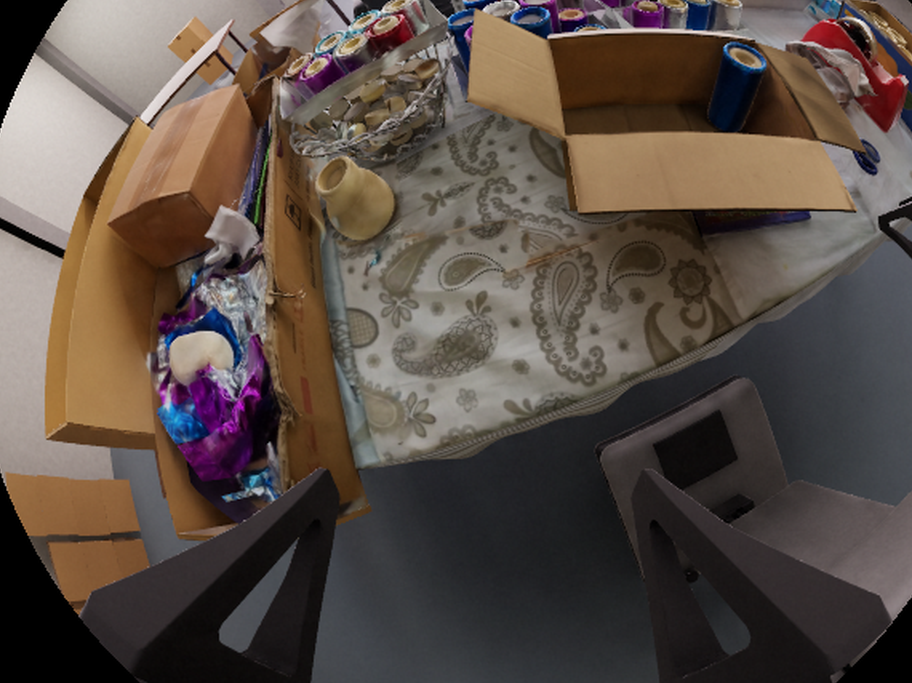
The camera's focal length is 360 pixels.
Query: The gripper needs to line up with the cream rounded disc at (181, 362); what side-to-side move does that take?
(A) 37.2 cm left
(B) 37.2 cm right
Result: (A)
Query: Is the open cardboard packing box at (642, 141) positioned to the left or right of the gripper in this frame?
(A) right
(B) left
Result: (A)
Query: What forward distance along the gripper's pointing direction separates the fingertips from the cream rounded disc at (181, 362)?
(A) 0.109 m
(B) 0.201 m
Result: (B)
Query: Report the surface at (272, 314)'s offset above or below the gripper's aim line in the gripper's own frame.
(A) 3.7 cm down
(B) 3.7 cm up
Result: (A)
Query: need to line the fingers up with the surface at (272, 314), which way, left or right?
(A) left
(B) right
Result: (A)
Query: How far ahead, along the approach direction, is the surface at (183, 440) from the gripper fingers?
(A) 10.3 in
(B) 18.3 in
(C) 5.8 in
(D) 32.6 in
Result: (C)
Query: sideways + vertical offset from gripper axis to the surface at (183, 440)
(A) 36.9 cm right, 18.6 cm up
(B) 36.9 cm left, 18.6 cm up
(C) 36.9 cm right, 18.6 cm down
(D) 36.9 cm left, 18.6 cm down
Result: (D)
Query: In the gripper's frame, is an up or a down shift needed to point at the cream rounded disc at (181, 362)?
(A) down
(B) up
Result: (A)
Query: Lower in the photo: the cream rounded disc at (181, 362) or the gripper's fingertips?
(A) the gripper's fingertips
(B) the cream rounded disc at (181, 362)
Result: (A)
